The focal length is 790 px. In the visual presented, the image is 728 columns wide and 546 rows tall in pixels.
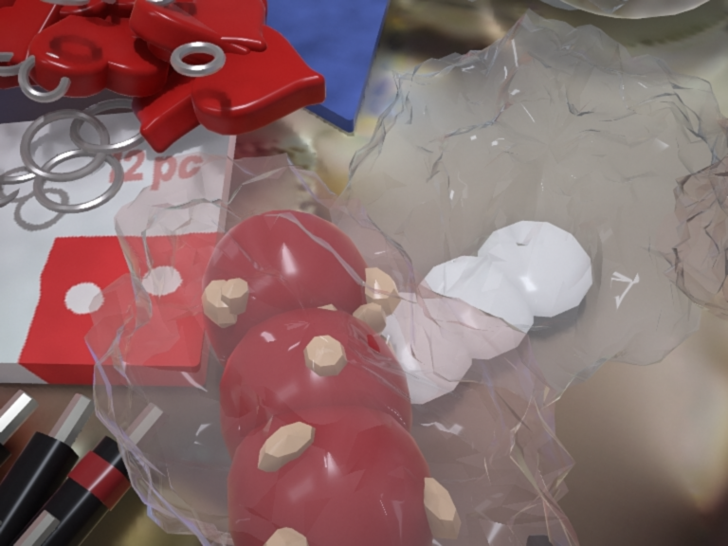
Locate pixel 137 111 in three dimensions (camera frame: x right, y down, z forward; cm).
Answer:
(-4.7, -3.4, 16.6)

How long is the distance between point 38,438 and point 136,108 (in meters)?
0.078

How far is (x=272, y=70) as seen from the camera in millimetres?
157

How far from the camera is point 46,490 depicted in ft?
0.375

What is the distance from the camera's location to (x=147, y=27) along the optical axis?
15.7 cm

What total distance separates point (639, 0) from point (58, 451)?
0.153 m

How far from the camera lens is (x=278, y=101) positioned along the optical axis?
0.506 ft

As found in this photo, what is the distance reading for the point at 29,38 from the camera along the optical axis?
0.536 ft

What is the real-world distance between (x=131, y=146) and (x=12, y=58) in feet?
0.101

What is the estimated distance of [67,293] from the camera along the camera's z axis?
14.2cm

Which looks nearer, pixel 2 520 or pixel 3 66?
pixel 2 520

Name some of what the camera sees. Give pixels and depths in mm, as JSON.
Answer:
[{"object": "clear plastic bag", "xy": [290, 292], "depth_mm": 100}]

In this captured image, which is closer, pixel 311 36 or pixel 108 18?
pixel 108 18

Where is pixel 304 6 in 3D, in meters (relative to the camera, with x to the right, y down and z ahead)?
(-0.015, -0.069, 0.203)

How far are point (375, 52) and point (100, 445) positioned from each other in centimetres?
12.2

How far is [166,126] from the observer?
16.0 cm

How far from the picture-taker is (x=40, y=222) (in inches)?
6.00

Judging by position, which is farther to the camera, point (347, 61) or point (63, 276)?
point (347, 61)
